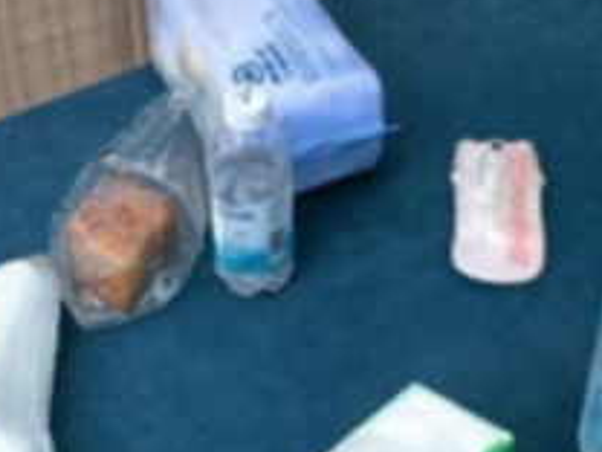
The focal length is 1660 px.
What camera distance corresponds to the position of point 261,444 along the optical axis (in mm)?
1080

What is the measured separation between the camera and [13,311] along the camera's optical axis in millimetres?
1101

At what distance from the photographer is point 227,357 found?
44.63 inches

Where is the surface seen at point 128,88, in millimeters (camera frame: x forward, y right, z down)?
(1334, -138, -110)

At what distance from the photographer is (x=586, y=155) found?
1.271 metres

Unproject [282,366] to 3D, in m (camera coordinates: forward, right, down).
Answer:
(1.128, -0.013, 0.095)

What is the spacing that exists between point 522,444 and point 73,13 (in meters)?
1.130

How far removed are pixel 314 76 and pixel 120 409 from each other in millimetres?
273

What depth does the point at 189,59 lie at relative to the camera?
1.228m

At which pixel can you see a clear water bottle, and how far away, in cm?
[247, 192], 109.1 cm

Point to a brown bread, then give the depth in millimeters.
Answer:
(131,233), 1125 millimeters

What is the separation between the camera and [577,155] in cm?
127.2

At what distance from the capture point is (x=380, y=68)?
1.347 metres

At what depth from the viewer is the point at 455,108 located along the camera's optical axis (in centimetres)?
131.1
